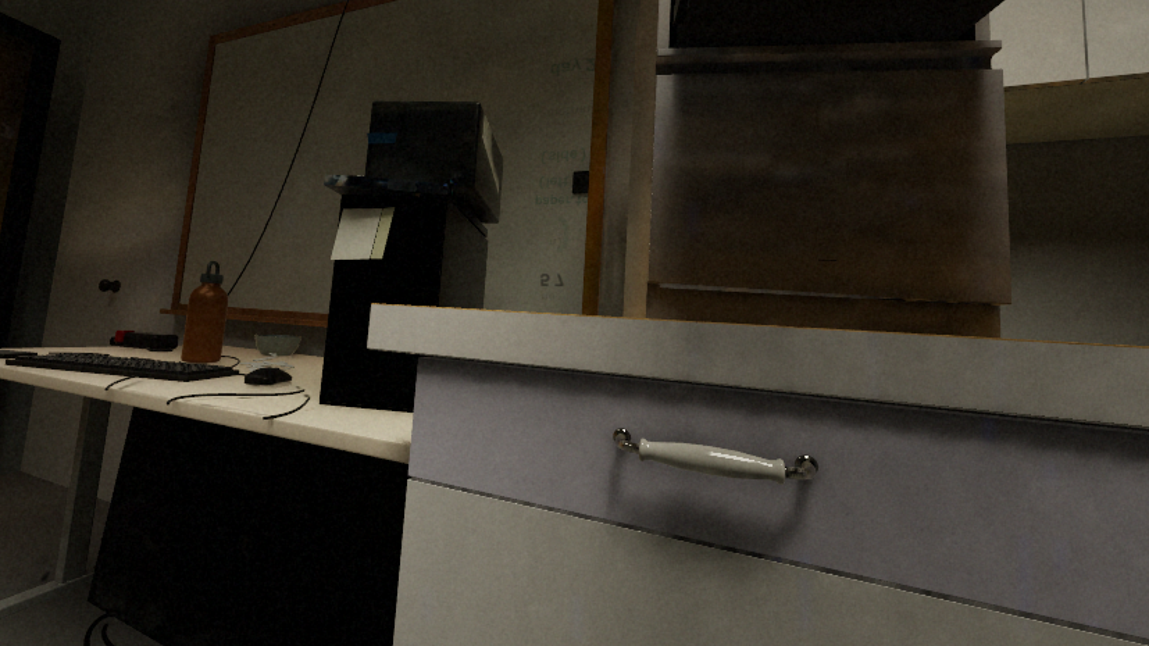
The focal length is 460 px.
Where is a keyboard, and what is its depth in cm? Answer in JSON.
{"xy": [65, 363], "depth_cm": 101.3}
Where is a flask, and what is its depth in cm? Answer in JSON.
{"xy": [211, 325], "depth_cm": 129.1}
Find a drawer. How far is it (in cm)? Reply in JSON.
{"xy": [1012, 479], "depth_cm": 28.4}
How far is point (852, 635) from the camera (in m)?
0.304
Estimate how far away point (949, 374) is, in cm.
29.2
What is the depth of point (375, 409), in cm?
80.8
